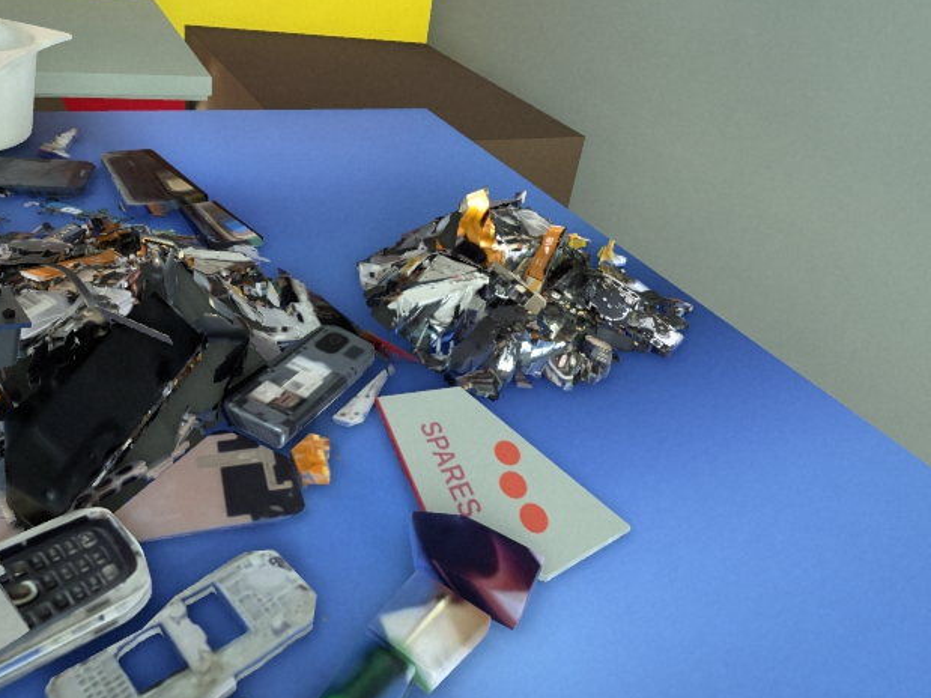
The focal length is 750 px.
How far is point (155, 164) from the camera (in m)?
0.751
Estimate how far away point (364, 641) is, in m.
0.338
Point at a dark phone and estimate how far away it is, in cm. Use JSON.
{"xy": [95, 421], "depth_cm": 40.8}
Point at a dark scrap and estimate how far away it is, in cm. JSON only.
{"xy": [238, 363], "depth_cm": 49.1}
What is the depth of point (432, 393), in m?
0.521
